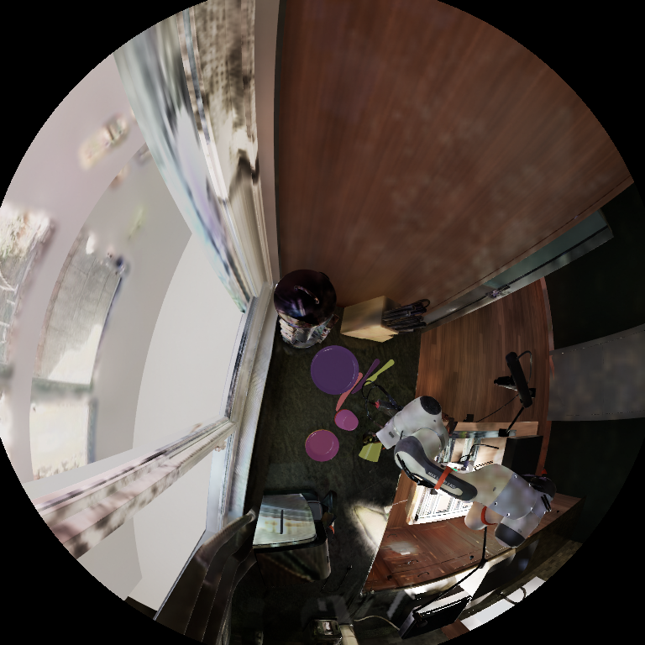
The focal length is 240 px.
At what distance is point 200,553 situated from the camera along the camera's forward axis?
0.234m

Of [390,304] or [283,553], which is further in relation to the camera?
[390,304]

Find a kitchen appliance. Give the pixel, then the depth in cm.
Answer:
[304, 543], 42.3 cm

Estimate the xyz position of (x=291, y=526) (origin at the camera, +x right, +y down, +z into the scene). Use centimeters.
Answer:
(-9.1, 58.7, 49.7)

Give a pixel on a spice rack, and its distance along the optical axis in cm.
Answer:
(306, 295), 59.6 cm

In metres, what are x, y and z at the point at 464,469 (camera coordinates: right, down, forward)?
(0.694, 0.714, 0.846)

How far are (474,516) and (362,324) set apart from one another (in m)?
0.870

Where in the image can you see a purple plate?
[327,368]

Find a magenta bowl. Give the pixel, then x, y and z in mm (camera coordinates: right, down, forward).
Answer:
[321,446], at (-5, 461, 795)

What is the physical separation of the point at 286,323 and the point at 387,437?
442 mm

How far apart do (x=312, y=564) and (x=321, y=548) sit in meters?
0.064

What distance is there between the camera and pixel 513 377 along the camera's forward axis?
18.62 inches

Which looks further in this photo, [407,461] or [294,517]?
[294,517]

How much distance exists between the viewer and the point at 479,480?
14.70 inches

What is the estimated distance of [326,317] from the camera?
59.5 cm

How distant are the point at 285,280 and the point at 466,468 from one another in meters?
1.206

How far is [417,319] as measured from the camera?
64.4cm

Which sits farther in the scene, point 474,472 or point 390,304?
point 390,304

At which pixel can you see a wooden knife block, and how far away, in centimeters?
[374, 329], 77.8 centimeters

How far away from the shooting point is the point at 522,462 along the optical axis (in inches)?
35.25

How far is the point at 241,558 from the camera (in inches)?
15.55

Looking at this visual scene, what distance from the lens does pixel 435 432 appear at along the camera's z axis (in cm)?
54.1
